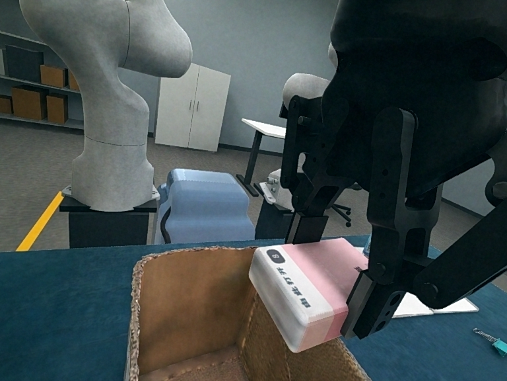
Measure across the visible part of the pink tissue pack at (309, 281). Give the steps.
Actual span ≈ 5.6 cm
Edge pixels: (305, 243), (317, 345)
Span in pixels = √((317 − 305)² + (345 − 243)²) = 103 px
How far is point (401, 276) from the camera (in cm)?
9.5
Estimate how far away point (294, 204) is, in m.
0.147
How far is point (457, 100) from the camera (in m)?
0.077
